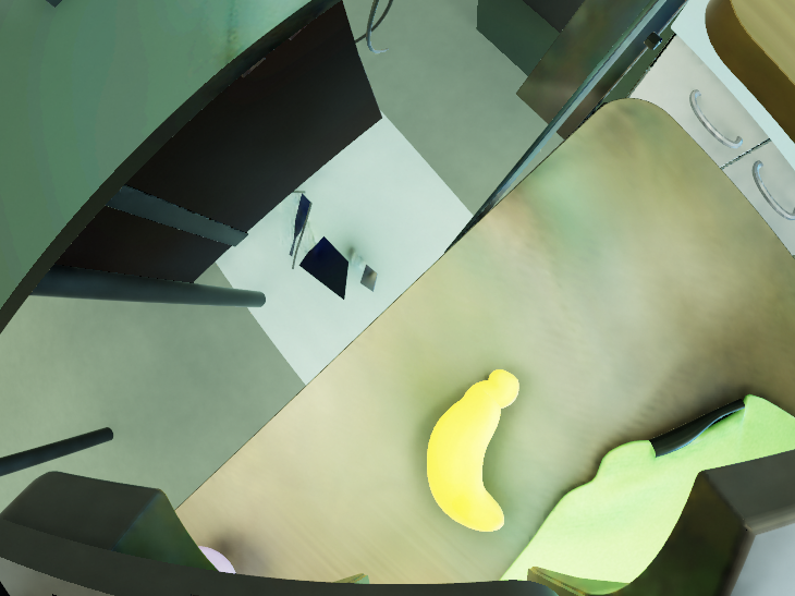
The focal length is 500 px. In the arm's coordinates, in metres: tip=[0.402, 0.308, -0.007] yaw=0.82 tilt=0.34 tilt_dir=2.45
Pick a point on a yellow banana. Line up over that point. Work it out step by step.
Yellow banana: at (466, 447)
Spot straight below the gripper: (450, 517)
Gap right in the picture ≈ 0.008 m
Gap up in the picture ≈ 0.033 m
Picture right, in the arm's axes = (cos(yaw), sin(yaw)) = (cos(0.82), sin(0.82)) = (0.682, 0.731)
Picture up, in the arm's axes = (-sin(yaw), cos(yaw)) = (-0.731, 0.682)
Move = gap right × picture right + gap up × picture up = 0.008 × (0.682, 0.731) + 0.033 × (-0.731, 0.682) = (-0.019, 0.028) m
New position = tip + move = (0.402, 0.308) + (-0.019, 0.028) = (0.383, 0.336) m
Length of the move = √((-0.019)² + 0.028²) = 0.034 m
Lined up before moving (within 0.02 m)? 0.034 ≥ 0.02, so no
